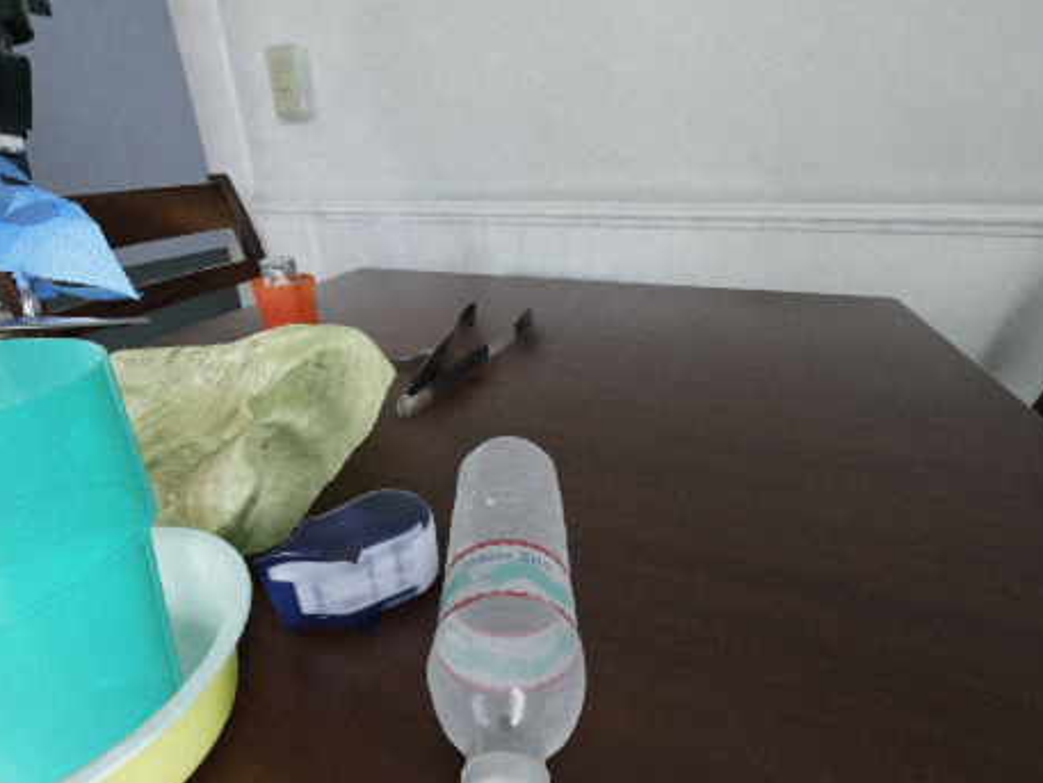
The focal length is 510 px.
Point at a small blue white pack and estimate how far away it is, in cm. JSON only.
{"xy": [329, 574], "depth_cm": 24.6}
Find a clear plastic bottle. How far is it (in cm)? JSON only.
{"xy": [514, 622], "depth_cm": 19.0}
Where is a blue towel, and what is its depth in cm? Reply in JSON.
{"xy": [21, 208], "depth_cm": 47.5}
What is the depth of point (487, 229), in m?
0.99
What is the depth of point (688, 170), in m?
0.83
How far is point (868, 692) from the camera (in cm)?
22.7
